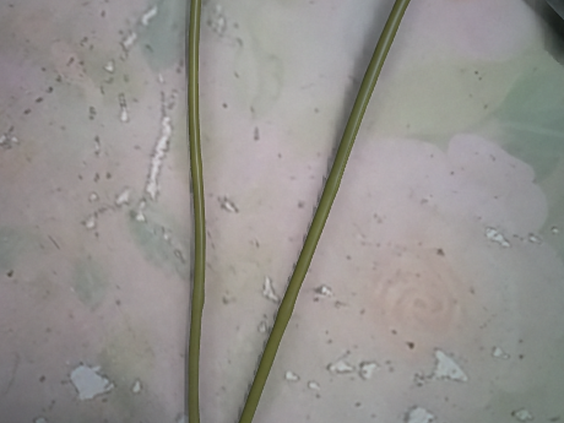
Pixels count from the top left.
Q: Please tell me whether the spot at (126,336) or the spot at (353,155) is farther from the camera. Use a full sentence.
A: Out of the spot at (126,336) and the spot at (353,155), the one further from the camera is the spot at (353,155).
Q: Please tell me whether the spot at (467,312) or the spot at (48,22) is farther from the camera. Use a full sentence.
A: Out of the spot at (467,312) and the spot at (48,22), the one further from the camera is the spot at (467,312).
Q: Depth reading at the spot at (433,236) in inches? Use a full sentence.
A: From where the picture was taken, the spot at (433,236) is about 6.3 inches away.
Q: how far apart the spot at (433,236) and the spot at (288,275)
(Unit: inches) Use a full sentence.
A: Measured in 3D, the distance from the spot at (433,236) to the spot at (288,275) is 2.3 inches.
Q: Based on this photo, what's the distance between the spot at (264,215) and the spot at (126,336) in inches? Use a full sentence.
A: The straight-line distance between the spot at (264,215) and the spot at (126,336) is 2.9 inches.
